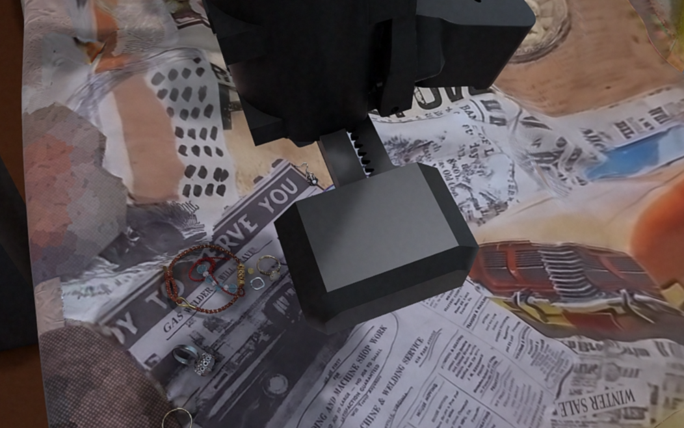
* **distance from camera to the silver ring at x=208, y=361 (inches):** 13.4
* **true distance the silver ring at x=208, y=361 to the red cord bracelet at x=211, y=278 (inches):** 2.6
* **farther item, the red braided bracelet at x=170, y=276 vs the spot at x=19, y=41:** spot at x=19, y=41
